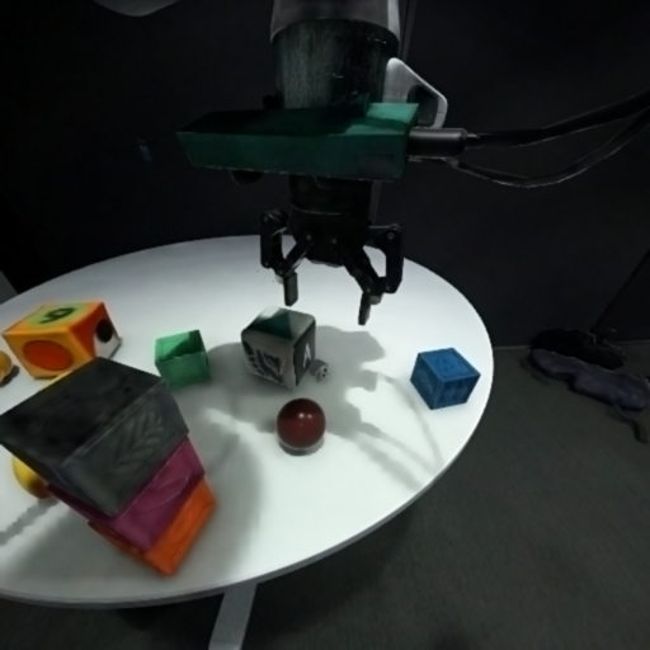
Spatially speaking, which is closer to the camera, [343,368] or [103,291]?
[343,368]

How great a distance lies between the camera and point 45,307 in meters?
0.36

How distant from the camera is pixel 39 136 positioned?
0.89 m

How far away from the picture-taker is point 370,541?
80.1 centimetres

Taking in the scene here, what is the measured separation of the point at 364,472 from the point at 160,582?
184mm

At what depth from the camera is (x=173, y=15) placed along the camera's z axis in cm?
75.7

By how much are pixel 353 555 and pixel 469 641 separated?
1.057 ft

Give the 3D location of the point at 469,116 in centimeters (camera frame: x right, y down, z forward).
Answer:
(52.3, -75.8, 92.1)

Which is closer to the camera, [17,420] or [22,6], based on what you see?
[17,420]

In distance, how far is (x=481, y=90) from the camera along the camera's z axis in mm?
885

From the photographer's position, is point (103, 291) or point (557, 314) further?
point (557, 314)

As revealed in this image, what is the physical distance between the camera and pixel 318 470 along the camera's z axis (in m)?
0.26

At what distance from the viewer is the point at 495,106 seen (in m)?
0.91

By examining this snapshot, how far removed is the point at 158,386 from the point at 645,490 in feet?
5.37

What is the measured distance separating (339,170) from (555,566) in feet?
4.05

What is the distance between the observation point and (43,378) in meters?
0.35

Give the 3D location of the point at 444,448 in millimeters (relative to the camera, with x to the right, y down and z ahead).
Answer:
(134, 139, 284)

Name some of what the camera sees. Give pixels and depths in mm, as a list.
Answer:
- orange cube (179, 533): 194 mm
- white black cube (283, 352): 311 mm
- plum (309, 424): 256 mm
- green cube (177, 362): 328 mm
- grey cube (123, 413): 126 mm
- pink cube (132, 528): 149 mm
